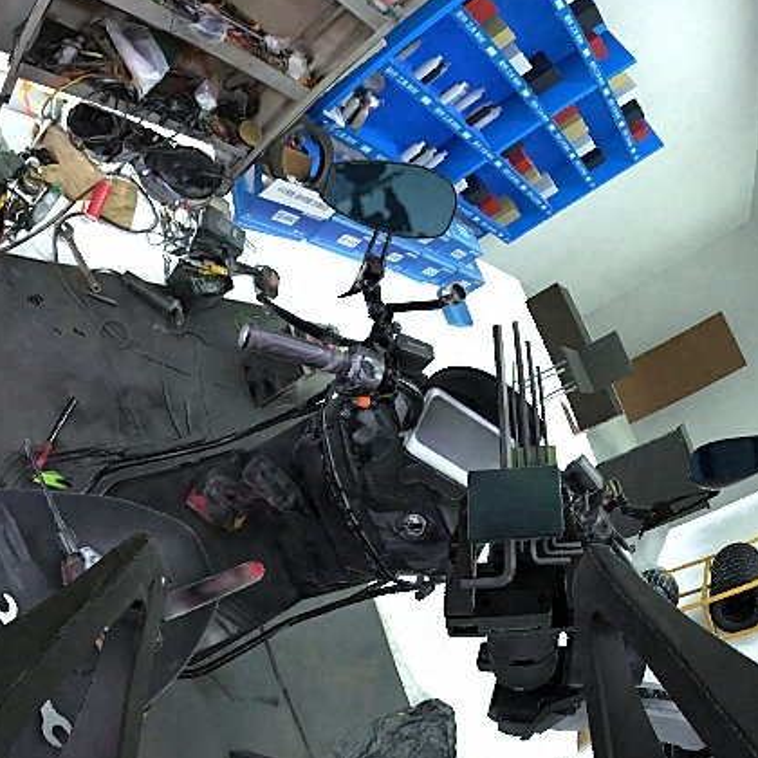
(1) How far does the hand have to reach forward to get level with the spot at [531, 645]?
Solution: Along where the gripper points, the separation between its tips and the spot at [531, 645] is 9.6cm.
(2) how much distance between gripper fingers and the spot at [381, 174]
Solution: From the fingertips, the distance to the spot at [381, 174] comes to 43.6cm.
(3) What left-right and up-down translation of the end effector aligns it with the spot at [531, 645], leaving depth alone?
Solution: You point straight at the spot at [531, 645] after moving 10.2cm right and 23.6cm down.
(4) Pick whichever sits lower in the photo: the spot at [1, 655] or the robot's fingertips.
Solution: The spot at [1, 655] is lower in the photo.
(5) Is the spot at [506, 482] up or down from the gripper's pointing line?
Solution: In the end effector's frame, the vertical direction toward the spot at [506, 482] is down.
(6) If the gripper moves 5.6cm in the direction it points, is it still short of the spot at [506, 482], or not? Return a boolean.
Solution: true
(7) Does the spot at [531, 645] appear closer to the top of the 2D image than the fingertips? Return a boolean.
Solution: False.
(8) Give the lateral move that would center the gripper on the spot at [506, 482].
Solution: Measured left/right from the fingertips, the spot at [506, 482] sits 7.2cm right.
